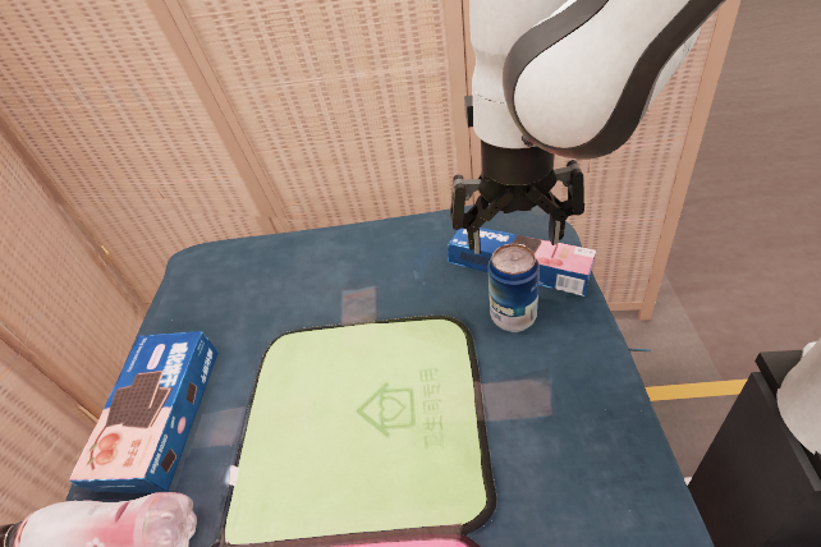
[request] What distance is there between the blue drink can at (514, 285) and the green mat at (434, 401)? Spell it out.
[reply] One hundred seventy-five millimetres
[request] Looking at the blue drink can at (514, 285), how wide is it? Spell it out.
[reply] Sixty-one millimetres
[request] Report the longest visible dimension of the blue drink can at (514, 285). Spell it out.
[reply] One hundred twenty millimetres
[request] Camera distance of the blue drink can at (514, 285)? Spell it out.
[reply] Six hundred thirty-five millimetres
